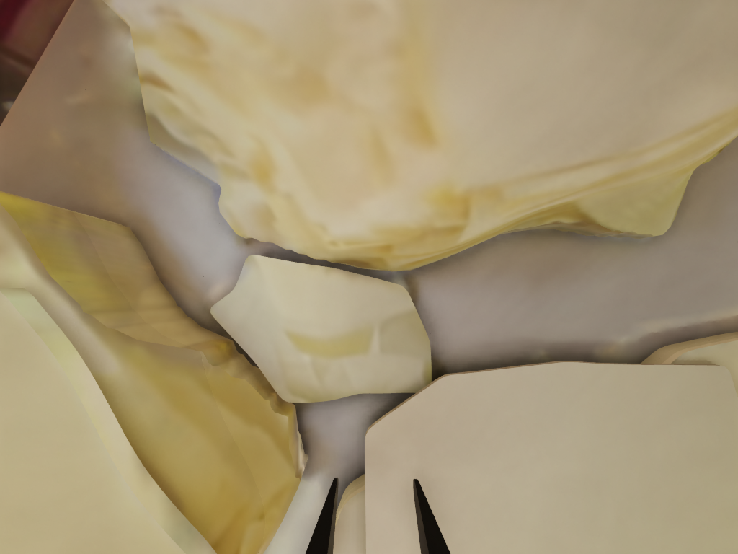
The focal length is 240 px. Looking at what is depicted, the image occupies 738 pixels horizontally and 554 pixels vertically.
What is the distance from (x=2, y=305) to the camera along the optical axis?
7.3 cm

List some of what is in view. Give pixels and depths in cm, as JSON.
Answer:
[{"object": "small pale yellow cloth", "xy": [293, 319], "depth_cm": 11.2}]

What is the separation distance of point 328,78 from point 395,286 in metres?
0.083

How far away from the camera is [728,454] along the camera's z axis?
0.351 ft

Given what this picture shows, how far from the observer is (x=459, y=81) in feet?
0.202

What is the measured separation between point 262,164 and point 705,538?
0.250 meters

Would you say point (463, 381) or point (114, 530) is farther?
point (463, 381)

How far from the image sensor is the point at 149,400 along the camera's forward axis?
89 millimetres

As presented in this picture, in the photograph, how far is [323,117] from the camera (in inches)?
3.24

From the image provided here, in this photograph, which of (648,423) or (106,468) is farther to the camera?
(648,423)

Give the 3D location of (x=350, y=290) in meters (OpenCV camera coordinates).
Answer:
(-0.009, 0.006, 0.116)

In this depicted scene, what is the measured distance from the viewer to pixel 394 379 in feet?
0.373

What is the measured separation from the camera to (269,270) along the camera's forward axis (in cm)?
11.7

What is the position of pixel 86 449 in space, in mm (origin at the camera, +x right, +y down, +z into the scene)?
(-80, 49, 68)

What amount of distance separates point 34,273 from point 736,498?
294mm

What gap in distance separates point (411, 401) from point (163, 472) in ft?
0.312

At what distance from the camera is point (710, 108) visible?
61mm
